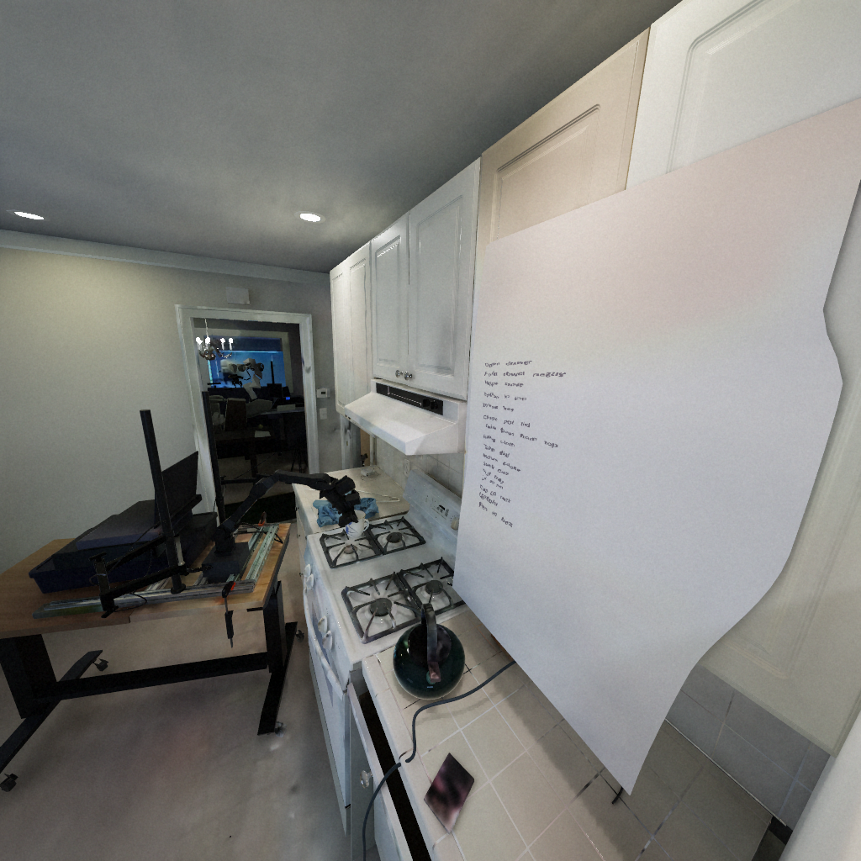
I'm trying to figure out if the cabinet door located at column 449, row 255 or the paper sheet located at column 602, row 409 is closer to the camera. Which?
the paper sheet
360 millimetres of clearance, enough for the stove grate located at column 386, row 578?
yes
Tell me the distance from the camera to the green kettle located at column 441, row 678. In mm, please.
approximately 837 millimetres
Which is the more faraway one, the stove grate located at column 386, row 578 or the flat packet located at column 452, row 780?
the stove grate
